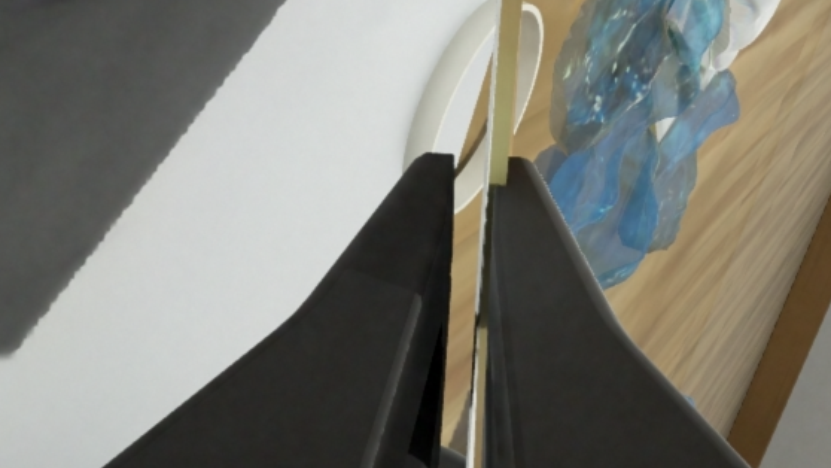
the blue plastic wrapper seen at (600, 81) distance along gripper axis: 35.8 centimetres
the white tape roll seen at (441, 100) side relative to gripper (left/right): left
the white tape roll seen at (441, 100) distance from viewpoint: 42.0 centimetres
